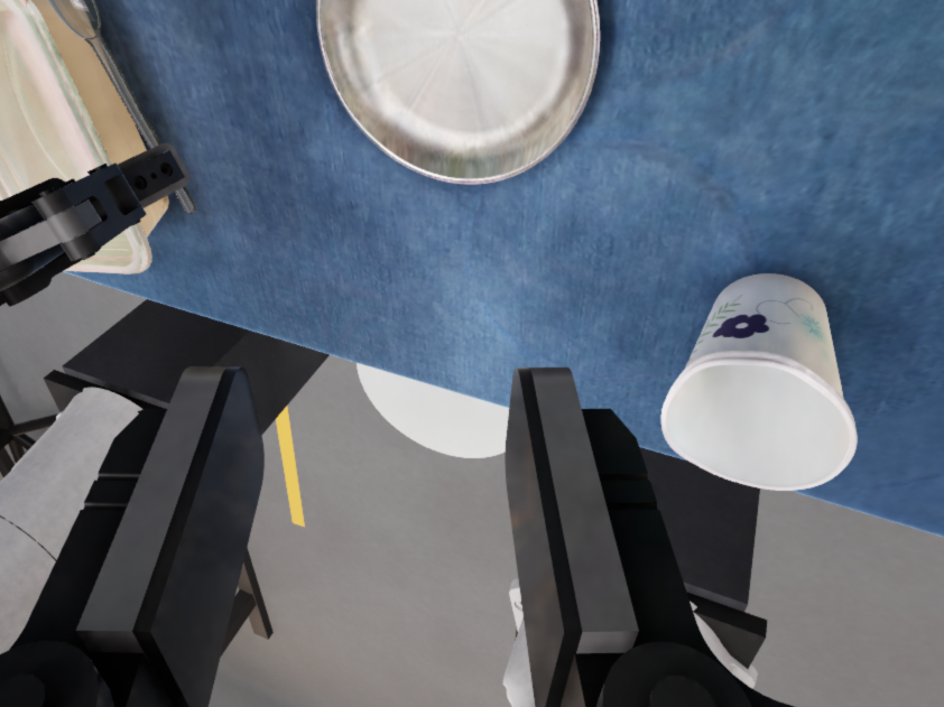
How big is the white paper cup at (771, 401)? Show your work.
Actual size: about 9.3 cm
Edges: (732, 480), (823, 302)
Apparent size = sqrt((823 - 732)^2 + (480 - 302)^2) = 200 px
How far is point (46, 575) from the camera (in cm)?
57.7
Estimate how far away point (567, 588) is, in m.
0.065
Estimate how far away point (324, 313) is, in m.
0.484
